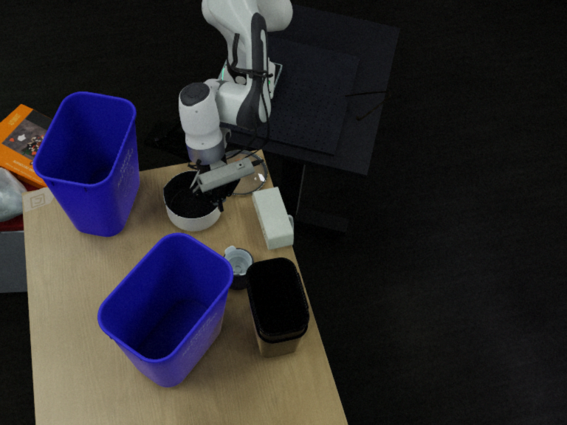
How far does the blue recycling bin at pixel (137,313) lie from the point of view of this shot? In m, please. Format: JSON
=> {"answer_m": 1.49}
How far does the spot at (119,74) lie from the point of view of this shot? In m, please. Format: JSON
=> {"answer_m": 3.05}
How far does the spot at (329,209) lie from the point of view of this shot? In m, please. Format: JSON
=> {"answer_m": 2.72}
